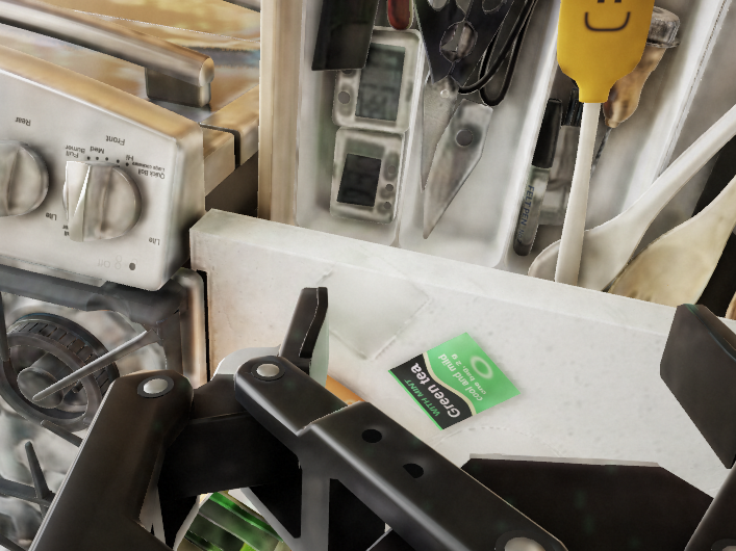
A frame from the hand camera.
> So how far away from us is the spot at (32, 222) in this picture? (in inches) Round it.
18in from the camera.
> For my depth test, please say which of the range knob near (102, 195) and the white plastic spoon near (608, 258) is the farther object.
The white plastic spoon is further.
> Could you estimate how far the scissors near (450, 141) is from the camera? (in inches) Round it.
19in.
